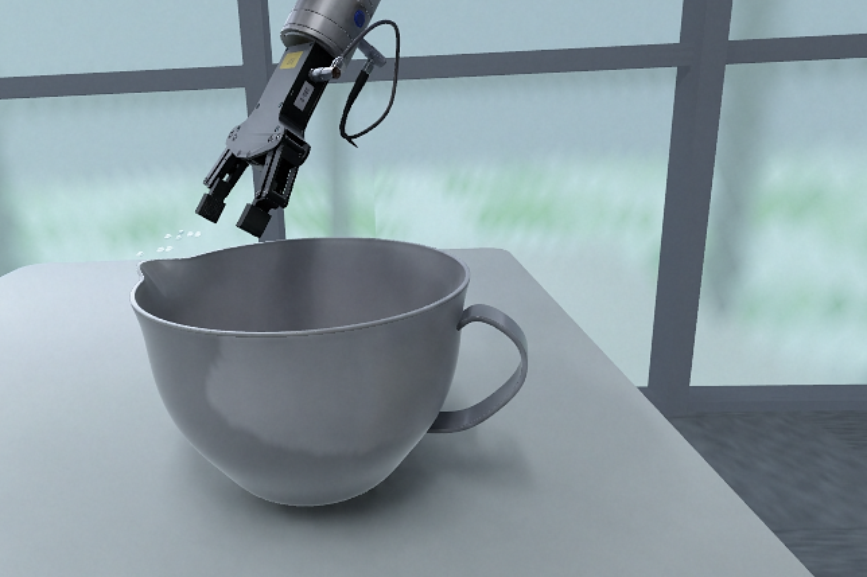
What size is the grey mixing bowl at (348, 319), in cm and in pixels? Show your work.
Actual span: about 20.2 cm
Opposite edges: (160, 394), (524, 336)
Span in the image = sqrt((524 - 160)^2 + (394 - 336)^2) = 369 px
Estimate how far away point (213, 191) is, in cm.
47.2
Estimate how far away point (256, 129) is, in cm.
44.5
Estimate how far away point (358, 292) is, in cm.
47.2
